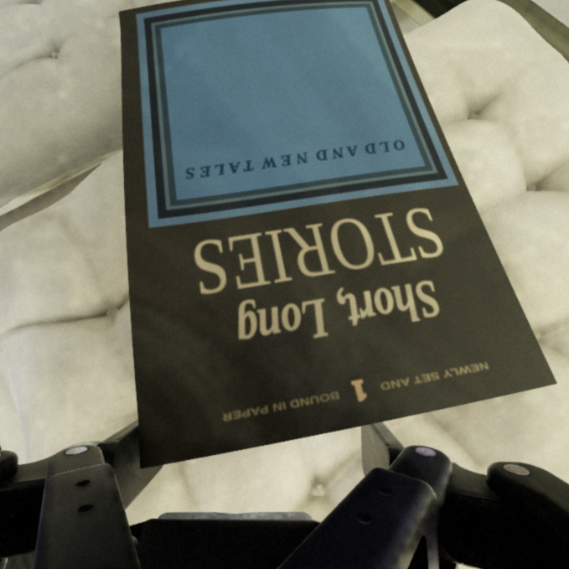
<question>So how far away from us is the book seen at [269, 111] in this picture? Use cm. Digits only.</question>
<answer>14.0</answer>
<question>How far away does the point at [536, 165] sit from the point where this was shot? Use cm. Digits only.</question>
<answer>18.8</answer>
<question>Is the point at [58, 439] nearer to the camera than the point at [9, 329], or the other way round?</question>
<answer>point at [58, 439]</answer>
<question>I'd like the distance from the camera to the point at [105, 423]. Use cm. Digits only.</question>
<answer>14.3</answer>
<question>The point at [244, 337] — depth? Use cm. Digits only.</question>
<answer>10.9</answer>
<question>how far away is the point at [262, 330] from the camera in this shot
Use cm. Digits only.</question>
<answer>11.0</answer>
